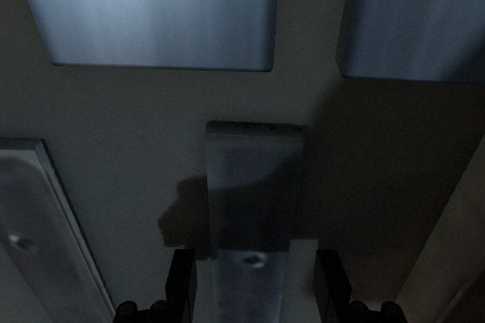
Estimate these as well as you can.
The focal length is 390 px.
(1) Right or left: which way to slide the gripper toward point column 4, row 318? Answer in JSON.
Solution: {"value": "left"}
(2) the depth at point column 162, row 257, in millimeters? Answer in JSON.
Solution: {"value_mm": 158}
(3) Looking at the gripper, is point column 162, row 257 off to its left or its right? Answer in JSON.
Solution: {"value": "left"}
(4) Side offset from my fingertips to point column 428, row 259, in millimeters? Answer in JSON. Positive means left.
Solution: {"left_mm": -69}
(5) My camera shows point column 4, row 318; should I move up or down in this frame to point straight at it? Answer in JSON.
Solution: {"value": "down"}
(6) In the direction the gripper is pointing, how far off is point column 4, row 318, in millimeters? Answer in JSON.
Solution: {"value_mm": 27}
